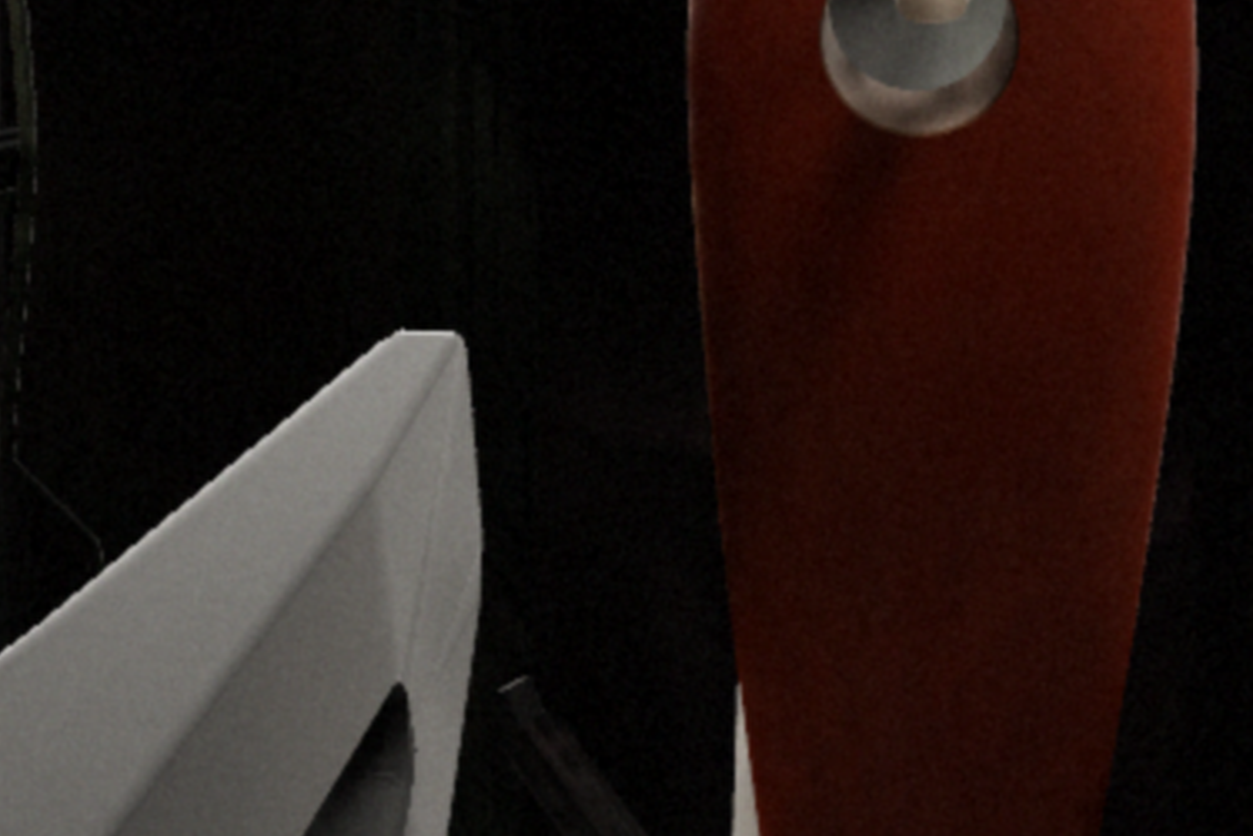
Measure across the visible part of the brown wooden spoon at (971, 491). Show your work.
Real size ≈ 2.1 cm
Endpoints: (719, 491), (1155, 491)
Size in the image = 1155 − 719 = 436 px
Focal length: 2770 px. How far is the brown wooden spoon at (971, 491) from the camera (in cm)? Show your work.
Depth = focal length × real size ÷ size in the image = 2770 × 2.1 ÷ 436 = 13.3 cm
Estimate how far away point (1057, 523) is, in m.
0.136
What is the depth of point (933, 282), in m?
0.132
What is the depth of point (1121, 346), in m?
0.133
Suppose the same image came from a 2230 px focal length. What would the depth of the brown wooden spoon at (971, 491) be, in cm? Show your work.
Depth = focal length × real size ÷ size in the image = 2230 × 2.1 ÷ 436 = 10.7 cm
